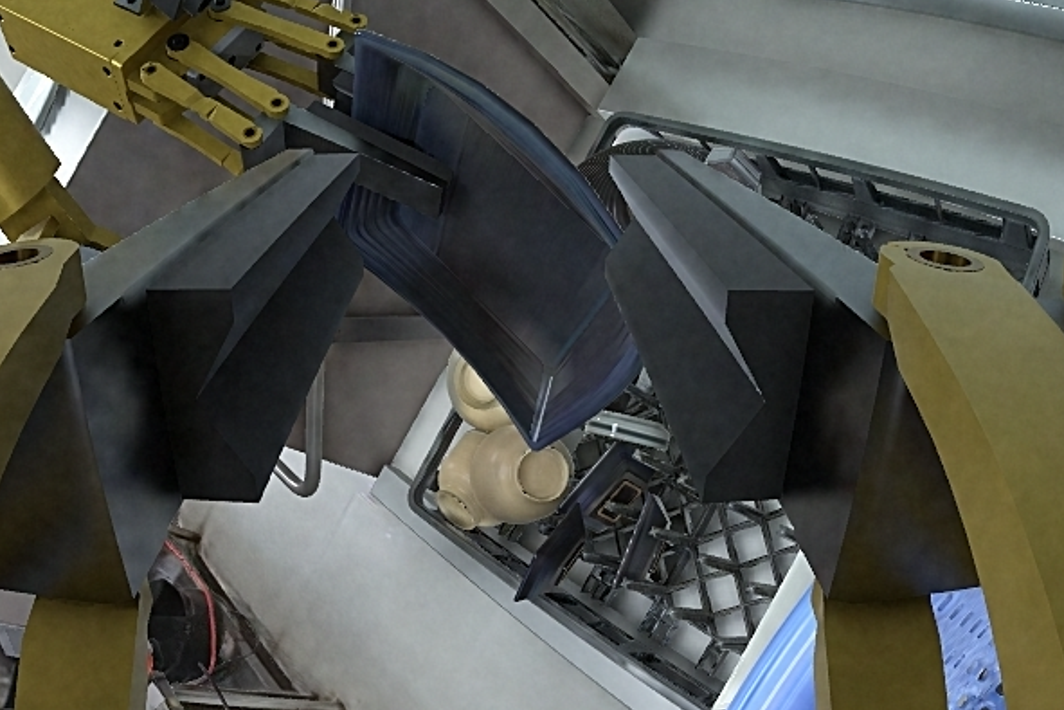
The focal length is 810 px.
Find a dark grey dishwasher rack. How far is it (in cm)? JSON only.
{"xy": [629, 637], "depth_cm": 69.6}
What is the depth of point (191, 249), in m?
0.072
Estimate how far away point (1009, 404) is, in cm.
3.1
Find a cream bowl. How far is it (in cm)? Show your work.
Pixel: (495, 485)
Opposite edges: (469, 461), (568, 493)
Span in the image = sqrt((568 - 469)^2 + (493 - 461)^2) = 104 px
True span ≈ 10.2 cm
Distance from the camera = focal length * true span / span in the image = 810 * 10.2 / 104 = 79.4 cm
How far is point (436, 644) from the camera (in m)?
1.852
